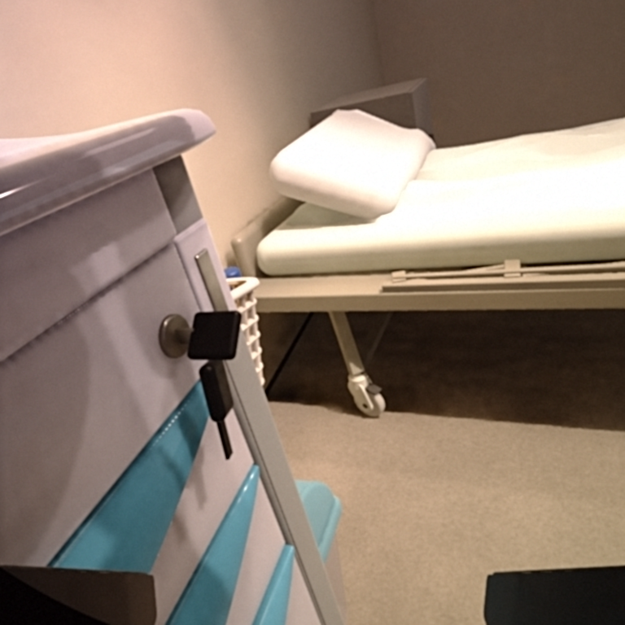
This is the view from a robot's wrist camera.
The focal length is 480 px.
right of the claw: the spot at [205, 286]? (yes/no) No.
How much further along its pointing direction must the tool tip go to reach the level of the spot at [205, 286] (m)? Just the number. 0.168
With respect to the gripper, is the spot at [158, 319] located on the left or on the right? left
How close are the fingertips to the spot at [253, 469], distance-wise (m)? Just the number. 0.204
Vertically, in the tool's frame, how far is it from the tool tip's line to the spot at [158, 319] (m)? Just the number. Use signs: + is down. -0.032
What's the forward offset of the spot at [158, 319] from the fingertips along the tool axis (m)? Just the number. 0.129
